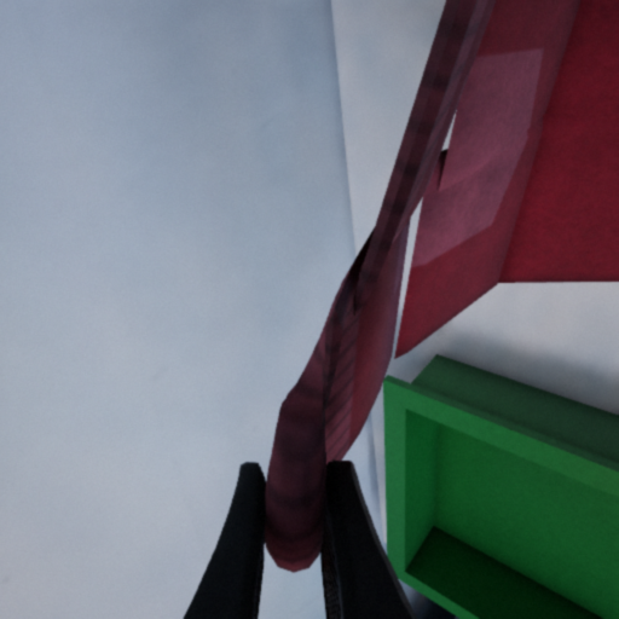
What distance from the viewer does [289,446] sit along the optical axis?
10.5cm

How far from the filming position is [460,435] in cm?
49.9

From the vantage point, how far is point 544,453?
358mm

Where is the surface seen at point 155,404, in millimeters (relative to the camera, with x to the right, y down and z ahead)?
(-103, 63, 336)

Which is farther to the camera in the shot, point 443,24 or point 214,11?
point 214,11

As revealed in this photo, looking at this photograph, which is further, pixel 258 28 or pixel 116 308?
pixel 258 28

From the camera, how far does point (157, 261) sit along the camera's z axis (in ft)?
1.030

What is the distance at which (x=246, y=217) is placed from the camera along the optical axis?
1.194 feet

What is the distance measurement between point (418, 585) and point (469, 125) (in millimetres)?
535

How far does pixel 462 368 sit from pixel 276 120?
26.5 centimetres

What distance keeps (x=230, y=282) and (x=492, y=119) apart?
23.7cm

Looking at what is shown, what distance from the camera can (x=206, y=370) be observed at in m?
0.366

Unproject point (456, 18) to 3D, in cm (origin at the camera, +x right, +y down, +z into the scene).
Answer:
(2.1, -4.1, 7.1)

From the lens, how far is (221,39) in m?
0.315

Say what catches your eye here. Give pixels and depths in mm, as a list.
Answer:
- jogging trousers (525, 166): 207 mm

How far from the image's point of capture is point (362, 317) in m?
0.130

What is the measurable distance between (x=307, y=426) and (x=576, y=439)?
33.7cm

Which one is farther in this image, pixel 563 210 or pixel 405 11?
pixel 405 11
